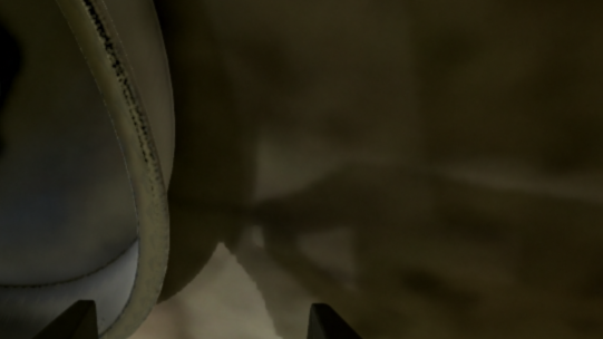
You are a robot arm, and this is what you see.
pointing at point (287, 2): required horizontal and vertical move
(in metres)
0.014 meters right, 0.053 meters up.
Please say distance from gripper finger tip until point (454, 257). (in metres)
0.057 meters.
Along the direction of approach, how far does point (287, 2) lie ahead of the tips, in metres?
0.017 meters.
